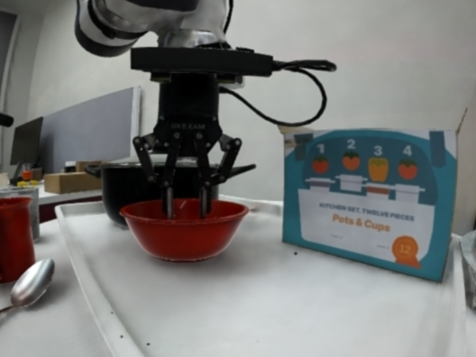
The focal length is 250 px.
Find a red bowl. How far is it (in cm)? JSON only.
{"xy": [190, 233], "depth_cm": 25.0}
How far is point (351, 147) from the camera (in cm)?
27.2
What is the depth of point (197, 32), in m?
0.239
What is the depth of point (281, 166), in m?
1.017
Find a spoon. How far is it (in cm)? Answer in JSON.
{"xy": [26, 297], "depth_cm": 16.8}
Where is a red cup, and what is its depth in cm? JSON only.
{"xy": [12, 235], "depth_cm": 19.0}
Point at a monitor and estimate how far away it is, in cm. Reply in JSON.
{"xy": [30, 141], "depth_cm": 152.7}
